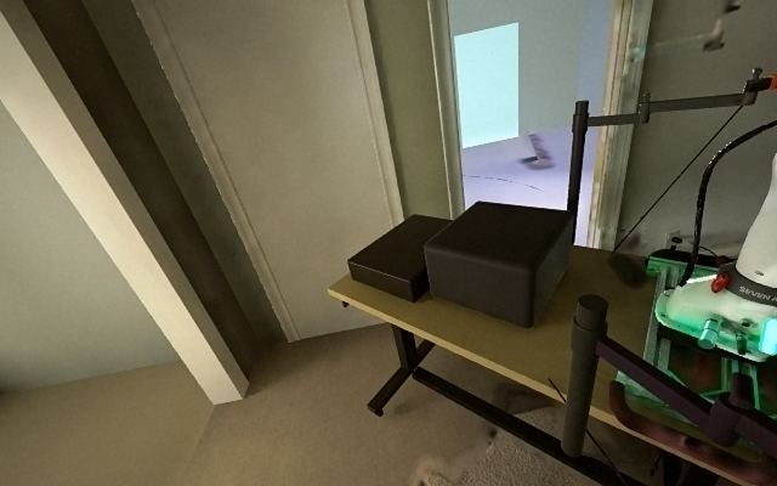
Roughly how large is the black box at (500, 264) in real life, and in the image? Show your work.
True size ≈ 41.4 cm
Edge pixels: (425, 256), (564, 271)
Apparent size = sqrt((564 - 425)^2 + (271 - 256)^2) = 140 px
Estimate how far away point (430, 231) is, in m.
1.23
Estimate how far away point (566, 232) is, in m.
0.90
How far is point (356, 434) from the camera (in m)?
1.54
